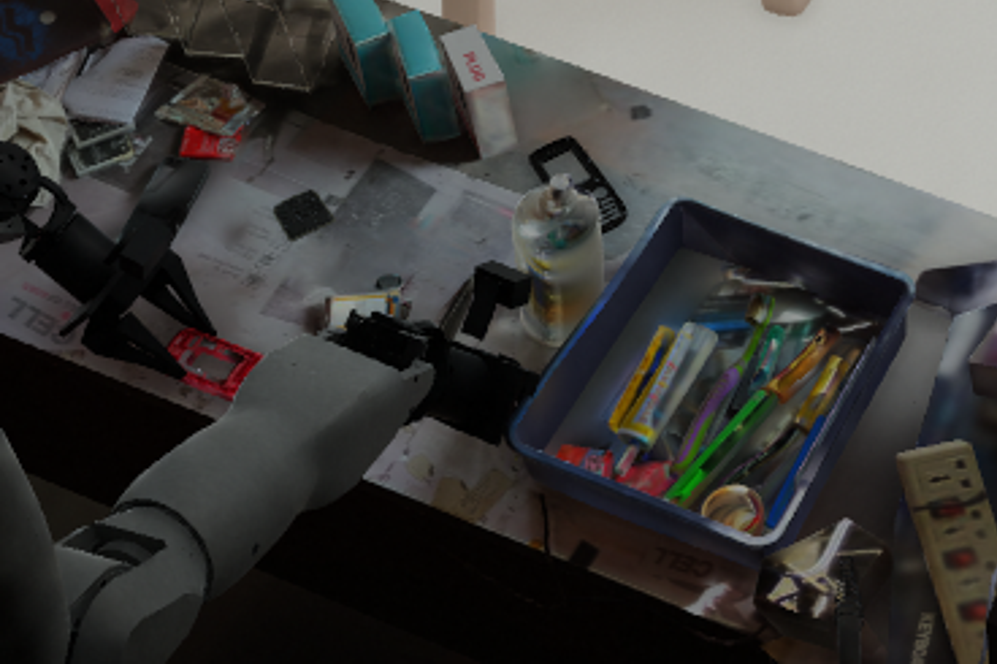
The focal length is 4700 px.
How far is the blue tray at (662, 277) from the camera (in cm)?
396.6
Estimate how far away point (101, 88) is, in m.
4.137
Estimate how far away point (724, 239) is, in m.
3.945
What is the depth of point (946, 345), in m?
3.863
